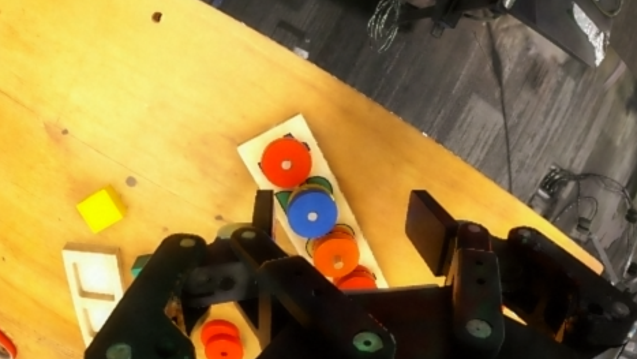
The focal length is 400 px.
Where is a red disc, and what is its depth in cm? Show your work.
Pixel: (274, 152)
Edges: (268, 144), (304, 180)
Span in pixels = sqrt((304 - 268)^2 + (180 - 144)^2) = 51 px
True span: about 3.7 cm
Distance = focal length * true span / span in pixels = 400 * 3.7 / 51 = 29.0 cm
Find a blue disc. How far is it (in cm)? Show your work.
Pixel: (329, 210)
Edges: (293, 231), (329, 195)
Span in pixels = sqrt((329 - 293)^2 + (231 - 195)^2) = 51 px
True span: about 3.8 cm
Distance = focal length * true span / span in pixels = 400 * 3.8 / 51 = 29.8 cm
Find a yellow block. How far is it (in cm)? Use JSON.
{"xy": [108, 205], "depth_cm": 29.1}
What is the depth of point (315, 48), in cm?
112.7
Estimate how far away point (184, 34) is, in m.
0.28
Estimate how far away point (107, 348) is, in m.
0.07
